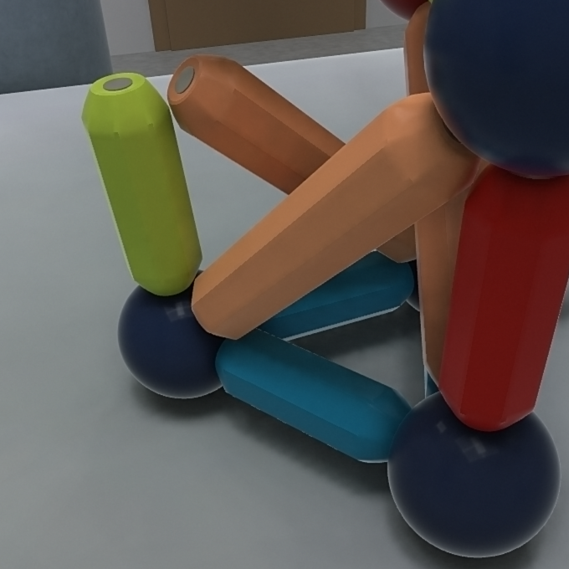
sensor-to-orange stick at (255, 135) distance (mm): 150
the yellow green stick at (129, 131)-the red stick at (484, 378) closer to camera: red stick
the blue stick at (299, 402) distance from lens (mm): 156
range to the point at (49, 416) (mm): 188
